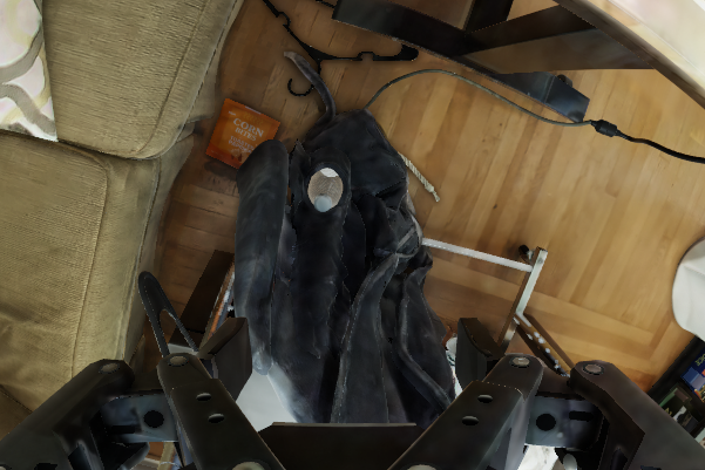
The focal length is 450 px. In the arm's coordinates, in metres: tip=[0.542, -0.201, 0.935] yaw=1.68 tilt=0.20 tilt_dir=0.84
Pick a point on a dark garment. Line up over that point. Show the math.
Dark garment: pixel (341, 302)
Where the gripper would land: (311, 140)
Gap right in the picture ≈ 0.026 m
Gap up in the picture ≈ -0.179 m
Picture right, in the arm's axes = (cos(yaw), sin(yaw)) = (cos(1.68), sin(1.68)) = (-0.109, 0.994)
Picture up, in the arm's axes = (-sin(yaw), cos(yaw)) = (-0.994, -0.109)
Move = gap right · picture right + gap up · picture up = 0.026 · (-0.109, 0.994) + (-0.179) · (-0.994, -0.109) = (0.175, 0.045) m
Target = tip + move = (0.542, -0.201) + (0.175, 0.045) = (0.717, -0.156) m
Distance to move = √(0.175² + 0.045²) = 0.181 m
Lined up before moving (within 0.02 m)? 0.181 ≥ 0.02, so no
